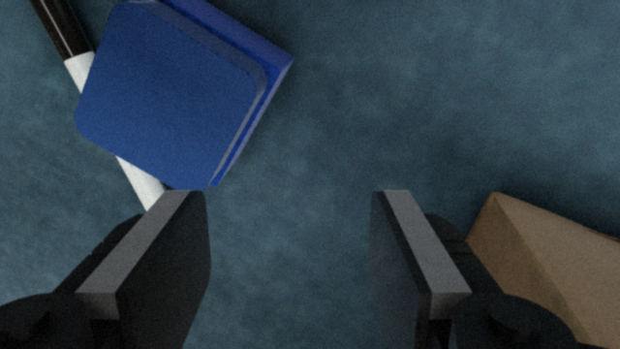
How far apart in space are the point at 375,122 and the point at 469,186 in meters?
0.063

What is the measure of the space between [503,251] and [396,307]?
155mm

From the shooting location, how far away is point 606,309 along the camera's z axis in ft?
0.485

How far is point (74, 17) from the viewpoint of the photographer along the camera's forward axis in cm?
21.1

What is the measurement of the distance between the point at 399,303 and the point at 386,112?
166 mm

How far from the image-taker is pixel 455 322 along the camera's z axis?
0.046 meters

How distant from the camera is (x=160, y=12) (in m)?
0.160

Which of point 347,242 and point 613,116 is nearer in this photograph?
point 613,116

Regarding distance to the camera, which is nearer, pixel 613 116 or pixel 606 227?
pixel 613 116

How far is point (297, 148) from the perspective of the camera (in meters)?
0.233

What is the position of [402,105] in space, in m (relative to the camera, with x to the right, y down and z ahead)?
(0.047, -0.035, 0.217)

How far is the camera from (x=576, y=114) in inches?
8.25

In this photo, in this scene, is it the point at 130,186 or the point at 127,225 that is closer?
the point at 127,225

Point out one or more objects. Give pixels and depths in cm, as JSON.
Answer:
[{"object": "blue block", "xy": [192, 67], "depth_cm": 16.0}]

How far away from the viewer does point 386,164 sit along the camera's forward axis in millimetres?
231

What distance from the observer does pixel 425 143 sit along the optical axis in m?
0.224

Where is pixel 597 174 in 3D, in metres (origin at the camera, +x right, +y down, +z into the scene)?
(0.148, 0.000, 0.220)

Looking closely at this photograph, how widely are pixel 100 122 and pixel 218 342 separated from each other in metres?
0.187
